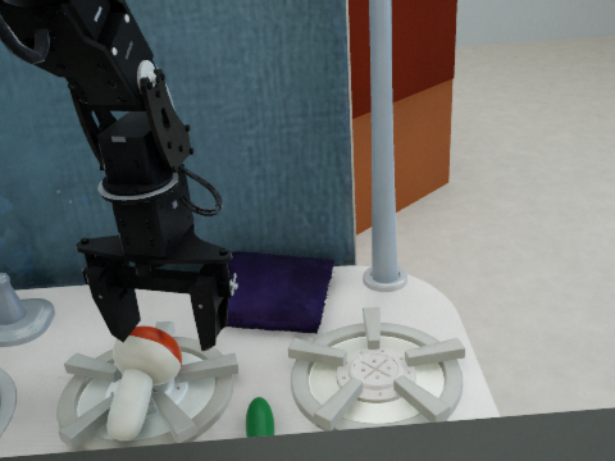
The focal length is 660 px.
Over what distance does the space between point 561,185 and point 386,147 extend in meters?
1.798

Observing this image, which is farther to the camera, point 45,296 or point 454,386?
point 45,296

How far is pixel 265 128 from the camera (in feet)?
1.925

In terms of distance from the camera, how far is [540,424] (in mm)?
291

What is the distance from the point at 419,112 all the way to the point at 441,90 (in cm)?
11.9

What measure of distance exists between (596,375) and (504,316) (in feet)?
0.849

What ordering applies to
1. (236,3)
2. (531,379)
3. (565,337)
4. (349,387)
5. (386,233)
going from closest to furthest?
1. (349,387)
2. (236,3)
3. (386,233)
4. (531,379)
5. (565,337)

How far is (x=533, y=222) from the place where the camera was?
1.961 metres

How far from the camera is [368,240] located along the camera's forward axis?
1929 mm

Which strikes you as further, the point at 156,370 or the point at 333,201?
the point at 333,201

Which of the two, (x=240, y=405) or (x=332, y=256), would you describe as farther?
(x=332, y=256)

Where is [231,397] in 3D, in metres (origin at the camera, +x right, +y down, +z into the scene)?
(-0.057, 0.125, 0.497)

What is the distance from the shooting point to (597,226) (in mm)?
1915

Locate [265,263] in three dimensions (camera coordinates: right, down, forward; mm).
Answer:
(-39, 31, 628)

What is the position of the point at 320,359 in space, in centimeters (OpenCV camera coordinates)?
(1.0, 9.9, 51.1)

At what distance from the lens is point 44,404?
0.506 meters

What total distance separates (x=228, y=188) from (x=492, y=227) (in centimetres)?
147.4

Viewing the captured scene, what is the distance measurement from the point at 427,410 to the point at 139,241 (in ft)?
0.728

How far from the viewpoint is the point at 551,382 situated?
4.429ft

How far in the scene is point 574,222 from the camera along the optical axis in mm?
1944

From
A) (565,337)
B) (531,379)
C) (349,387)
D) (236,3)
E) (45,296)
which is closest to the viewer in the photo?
(349,387)

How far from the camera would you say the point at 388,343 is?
539 mm

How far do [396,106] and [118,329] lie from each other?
1.582 m
